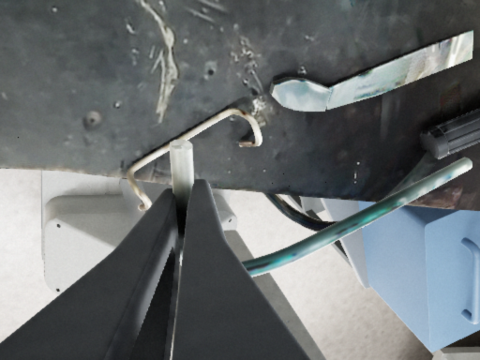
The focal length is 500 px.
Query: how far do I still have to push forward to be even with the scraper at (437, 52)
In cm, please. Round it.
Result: 24 cm more.
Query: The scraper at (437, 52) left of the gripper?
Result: No
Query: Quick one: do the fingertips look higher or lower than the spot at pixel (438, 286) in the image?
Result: In the image, the fingertips appear higher than the spot at pixel (438, 286).
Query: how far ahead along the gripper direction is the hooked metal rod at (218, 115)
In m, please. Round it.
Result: That'd be 0.18 m.
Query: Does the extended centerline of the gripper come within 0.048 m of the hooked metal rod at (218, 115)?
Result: No
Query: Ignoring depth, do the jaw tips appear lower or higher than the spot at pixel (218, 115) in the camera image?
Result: In the camera image, the jaw tips appear lower than the spot at pixel (218, 115).
